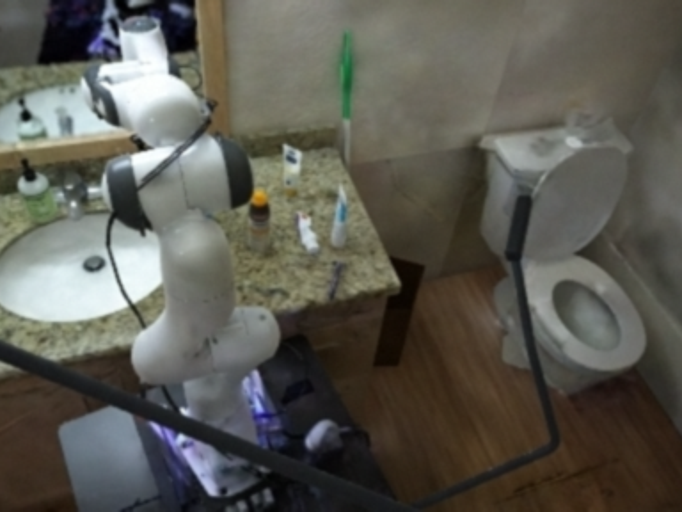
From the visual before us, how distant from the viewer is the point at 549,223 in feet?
7.390

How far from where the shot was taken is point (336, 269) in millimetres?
1638

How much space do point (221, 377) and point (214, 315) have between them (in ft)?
0.716

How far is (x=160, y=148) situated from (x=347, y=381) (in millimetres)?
1217

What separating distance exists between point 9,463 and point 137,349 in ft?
2.985

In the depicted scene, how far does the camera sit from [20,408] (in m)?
1.584

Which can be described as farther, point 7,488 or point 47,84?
point 7,488

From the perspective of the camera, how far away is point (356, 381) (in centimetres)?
203.5

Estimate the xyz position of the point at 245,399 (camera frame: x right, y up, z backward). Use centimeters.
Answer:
(-20.0, -30.1, -137.5)

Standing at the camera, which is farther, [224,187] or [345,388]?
[345,388]

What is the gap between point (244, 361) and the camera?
1152mm

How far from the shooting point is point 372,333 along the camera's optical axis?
6.060ft

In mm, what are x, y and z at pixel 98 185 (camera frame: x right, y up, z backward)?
(-646, 187, -1768)

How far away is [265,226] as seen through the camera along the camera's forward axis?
1.610 metres

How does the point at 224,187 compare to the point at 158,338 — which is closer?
the point at 224,187

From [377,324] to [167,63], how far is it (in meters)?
0.904

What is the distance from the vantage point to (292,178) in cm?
177.4
